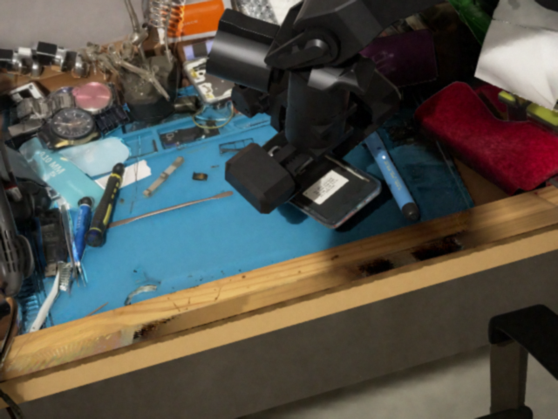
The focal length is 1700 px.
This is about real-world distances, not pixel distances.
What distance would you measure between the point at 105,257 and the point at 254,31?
320 millimetres

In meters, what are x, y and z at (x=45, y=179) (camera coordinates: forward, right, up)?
(1.798, -0.247, 0.032)

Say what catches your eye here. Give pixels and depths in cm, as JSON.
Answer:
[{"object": "pink faced watch", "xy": [91, 103], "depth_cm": 184.8}, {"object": "teal card", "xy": [76, 180], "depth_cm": 179.7}, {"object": "dark wristwatch", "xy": [72, 137], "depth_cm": 181.5}]

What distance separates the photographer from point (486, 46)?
1.754m

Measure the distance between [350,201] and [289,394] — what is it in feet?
2.831

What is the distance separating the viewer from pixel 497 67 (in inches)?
68.81

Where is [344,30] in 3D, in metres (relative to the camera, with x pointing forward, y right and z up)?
(1.467, 0.057, 0.155)

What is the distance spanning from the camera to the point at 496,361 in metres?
1.869

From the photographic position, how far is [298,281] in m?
1.637

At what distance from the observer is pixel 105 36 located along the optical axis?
1.929 m

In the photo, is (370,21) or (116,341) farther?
(116,341)

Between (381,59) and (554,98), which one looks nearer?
(554,98)

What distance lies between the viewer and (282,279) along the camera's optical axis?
1.638 m

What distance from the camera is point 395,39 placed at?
185.7cm

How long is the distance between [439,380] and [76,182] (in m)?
0.883

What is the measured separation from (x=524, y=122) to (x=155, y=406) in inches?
35.01

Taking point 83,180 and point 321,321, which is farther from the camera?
point 321,321

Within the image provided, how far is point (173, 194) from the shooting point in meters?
1.775
